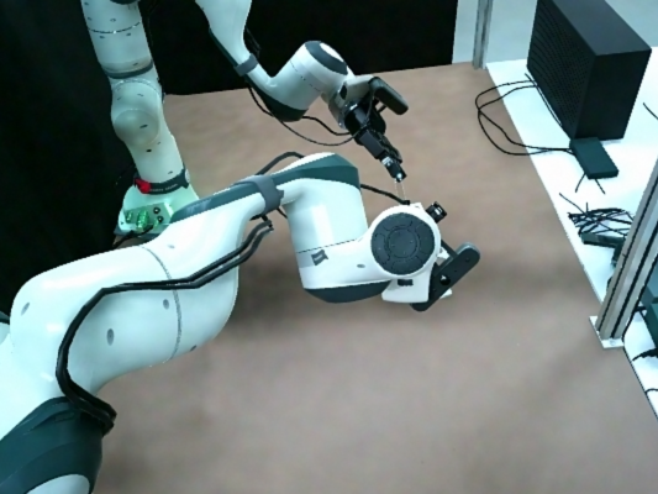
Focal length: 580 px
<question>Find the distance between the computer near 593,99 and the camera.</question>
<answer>1.57 metres</answer>
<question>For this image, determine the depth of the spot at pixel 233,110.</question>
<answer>1.96 metres</answer>
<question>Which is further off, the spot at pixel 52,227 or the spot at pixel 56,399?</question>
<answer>the spot at pixel 52,227</answer>
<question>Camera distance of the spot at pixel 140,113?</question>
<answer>1.25 metres</answer>
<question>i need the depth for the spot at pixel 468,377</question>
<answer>1.17 metres</answer>
